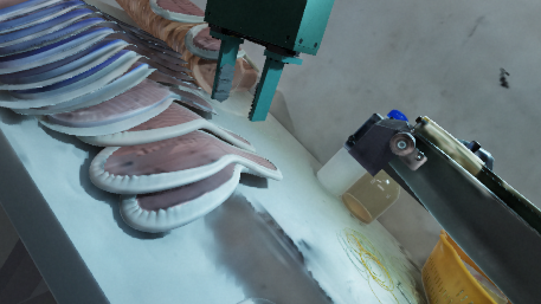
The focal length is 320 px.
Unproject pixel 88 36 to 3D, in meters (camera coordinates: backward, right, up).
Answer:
(-0.258, -0.153, 0.098)

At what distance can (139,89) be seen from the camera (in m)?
0.299

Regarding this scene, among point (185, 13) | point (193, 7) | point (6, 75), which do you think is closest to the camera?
point (6, 75)

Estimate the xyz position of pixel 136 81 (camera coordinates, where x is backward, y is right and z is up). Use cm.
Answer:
(-26.7, -11.5, 6.1)

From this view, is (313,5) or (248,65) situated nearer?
(313,5)

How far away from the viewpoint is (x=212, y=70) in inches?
18.96

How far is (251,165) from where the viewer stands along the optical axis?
345mm

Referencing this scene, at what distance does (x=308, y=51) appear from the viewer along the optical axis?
0.327m

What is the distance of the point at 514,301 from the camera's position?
247 mm

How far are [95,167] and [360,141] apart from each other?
0.217 m

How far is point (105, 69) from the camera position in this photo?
0.252 m

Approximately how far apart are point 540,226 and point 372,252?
0.261 m

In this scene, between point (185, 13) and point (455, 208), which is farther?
point (185, 13)

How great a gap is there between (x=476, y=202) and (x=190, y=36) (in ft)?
1.241

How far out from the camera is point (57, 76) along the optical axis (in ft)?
0.740

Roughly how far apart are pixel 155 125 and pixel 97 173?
0.070m

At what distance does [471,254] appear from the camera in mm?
259
